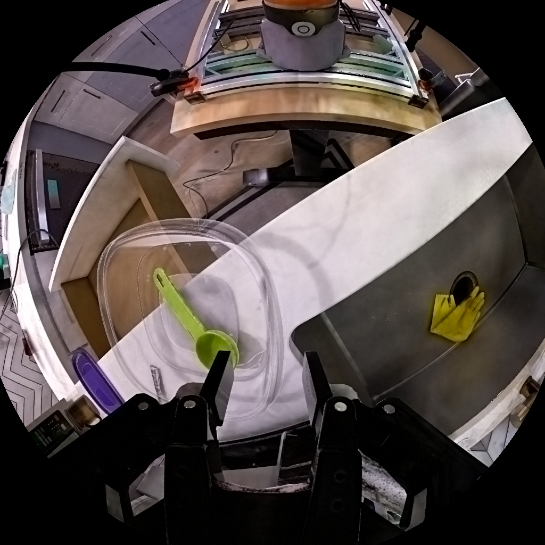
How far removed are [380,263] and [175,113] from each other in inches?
19.62

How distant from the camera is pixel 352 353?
0.40 metres

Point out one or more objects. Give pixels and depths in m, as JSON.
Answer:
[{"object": "green measuring spoon", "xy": [185, 314], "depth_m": 0.162}, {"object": "brown mug", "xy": [83, 399], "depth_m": 0.277}, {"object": "purple lid", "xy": [85, 368], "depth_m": 0.252}, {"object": "yellow glove", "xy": [444, 323], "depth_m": 0.350}]

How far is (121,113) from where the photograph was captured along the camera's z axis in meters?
0.79

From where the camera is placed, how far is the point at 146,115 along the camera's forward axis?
1.03 meters

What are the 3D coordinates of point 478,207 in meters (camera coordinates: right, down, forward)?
(0.516, -0.163, 0.293)

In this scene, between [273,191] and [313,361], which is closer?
[313,361]

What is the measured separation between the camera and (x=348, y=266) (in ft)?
0.49

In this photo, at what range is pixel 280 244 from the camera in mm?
153

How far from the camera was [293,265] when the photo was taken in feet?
0.51

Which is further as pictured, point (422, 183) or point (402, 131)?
point (402, 131)

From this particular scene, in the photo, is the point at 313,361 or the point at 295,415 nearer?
the point at 313,361

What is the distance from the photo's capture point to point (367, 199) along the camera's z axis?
13.7 centimetres

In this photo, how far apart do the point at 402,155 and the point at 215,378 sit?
20.3 centimetres

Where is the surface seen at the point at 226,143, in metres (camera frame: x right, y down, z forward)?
(-0.274, -0.764, 1.005)

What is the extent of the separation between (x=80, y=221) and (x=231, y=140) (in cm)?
99.9

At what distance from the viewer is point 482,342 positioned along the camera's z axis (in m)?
0.28

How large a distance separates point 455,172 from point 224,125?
41.3cm
